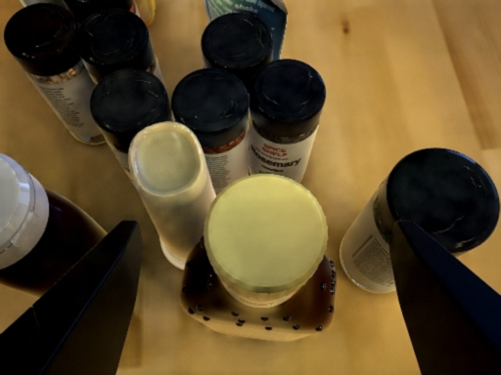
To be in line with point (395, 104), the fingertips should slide 5 inches right.
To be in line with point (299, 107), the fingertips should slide 1 inch right.
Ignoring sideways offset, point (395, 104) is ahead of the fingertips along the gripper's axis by 10 inches.
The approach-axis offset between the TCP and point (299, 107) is 6 inches.
